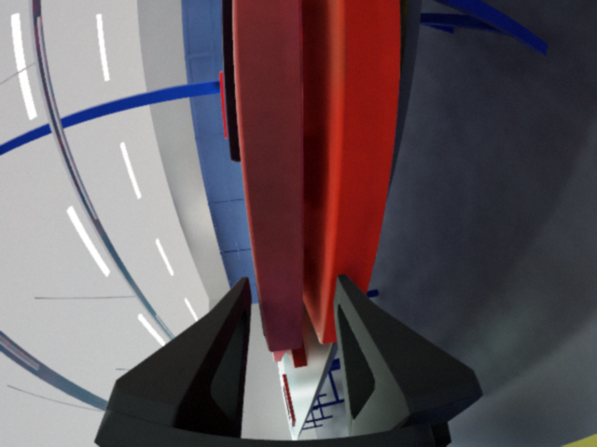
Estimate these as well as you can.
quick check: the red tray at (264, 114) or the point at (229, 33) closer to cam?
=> The red tray at (264, 114).
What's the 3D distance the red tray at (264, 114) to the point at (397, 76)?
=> Approximately 43mm.
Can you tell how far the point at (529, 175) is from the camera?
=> Approximately 597mm.
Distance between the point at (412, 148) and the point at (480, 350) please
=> Approximately 1052mm.
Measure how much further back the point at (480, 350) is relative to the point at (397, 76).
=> Approximately 768mm.
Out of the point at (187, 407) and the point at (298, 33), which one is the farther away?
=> The point at (298, 33).
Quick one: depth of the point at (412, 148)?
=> Approximately 1253mm.
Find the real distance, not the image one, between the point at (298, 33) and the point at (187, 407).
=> Approximately 100mm.
